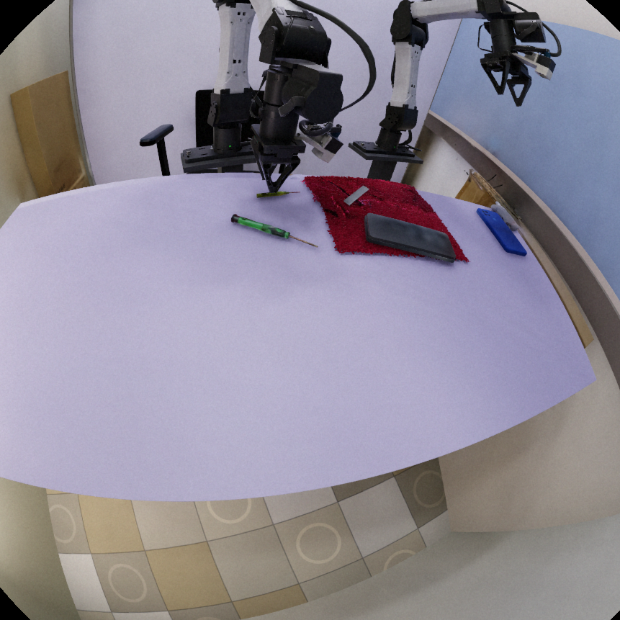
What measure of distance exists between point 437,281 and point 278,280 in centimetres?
24.6

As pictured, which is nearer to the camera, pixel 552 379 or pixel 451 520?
pixel 552 379

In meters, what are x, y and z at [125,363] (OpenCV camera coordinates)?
(-0.199, 0.055, 0.261)

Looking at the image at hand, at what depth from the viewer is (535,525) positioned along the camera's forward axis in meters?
0.484

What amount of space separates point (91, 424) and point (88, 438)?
0.59 inches

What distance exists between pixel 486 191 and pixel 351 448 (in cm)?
92.3

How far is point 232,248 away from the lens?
0.389 m

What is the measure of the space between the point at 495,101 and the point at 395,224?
2.870 feet

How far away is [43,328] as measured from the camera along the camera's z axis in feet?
0.854

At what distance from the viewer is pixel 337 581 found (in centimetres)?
71.1

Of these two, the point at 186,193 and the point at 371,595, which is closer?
the point at 186,193

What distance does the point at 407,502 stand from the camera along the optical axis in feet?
3.061

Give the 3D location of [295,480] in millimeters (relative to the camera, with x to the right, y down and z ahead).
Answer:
(-14, 151, 223)

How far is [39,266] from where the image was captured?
1.038 ft

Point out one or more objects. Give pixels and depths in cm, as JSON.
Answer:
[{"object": "red shag mat", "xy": [328, 191], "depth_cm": 52.0}, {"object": "blue phone", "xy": [506, 234], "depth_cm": 56.6}, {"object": "brown carton", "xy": [57, 172], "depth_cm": 102.5}, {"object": "dark grey rounded slab", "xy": [404, 229], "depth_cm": 45.9}]

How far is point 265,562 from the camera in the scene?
2.407 feet

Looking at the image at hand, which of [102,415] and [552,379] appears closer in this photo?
[102,415]

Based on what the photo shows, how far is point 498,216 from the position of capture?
61.8 cm
